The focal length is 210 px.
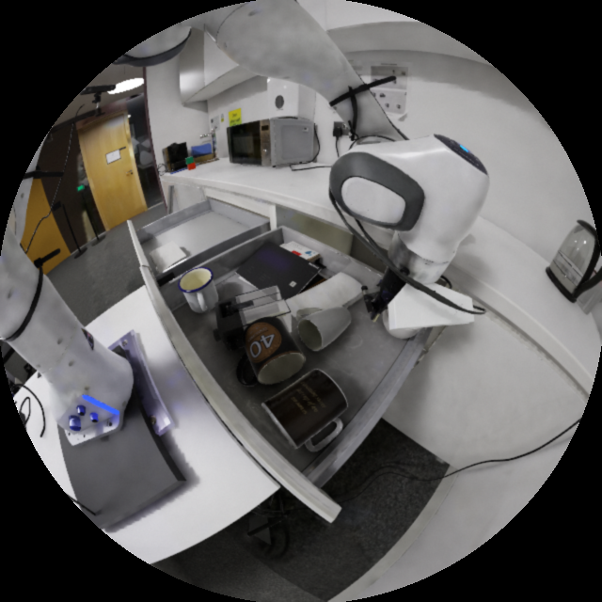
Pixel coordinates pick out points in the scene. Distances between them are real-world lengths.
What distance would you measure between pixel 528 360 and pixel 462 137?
0.780 metres

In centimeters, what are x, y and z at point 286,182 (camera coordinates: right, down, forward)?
(-5.0, -41.2, 64.4)

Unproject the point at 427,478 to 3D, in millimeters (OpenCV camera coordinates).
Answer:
(627, 879, 635)

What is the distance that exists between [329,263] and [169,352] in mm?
470

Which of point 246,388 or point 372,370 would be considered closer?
point 246,388

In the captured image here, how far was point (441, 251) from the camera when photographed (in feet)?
0.649

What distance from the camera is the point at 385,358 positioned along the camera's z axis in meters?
0.403

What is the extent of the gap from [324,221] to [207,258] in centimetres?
36.3

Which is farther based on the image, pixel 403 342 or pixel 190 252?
pixel 190 252

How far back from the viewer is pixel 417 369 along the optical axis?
509 mm

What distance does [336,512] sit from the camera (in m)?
0.131

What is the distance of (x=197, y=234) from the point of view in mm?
793

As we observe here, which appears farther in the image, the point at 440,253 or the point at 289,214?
the point at 289,214

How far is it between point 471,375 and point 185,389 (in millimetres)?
622

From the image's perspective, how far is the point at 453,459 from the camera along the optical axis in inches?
21.25

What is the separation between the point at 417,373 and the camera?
51.7 cm

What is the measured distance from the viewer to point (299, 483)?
15.7cm
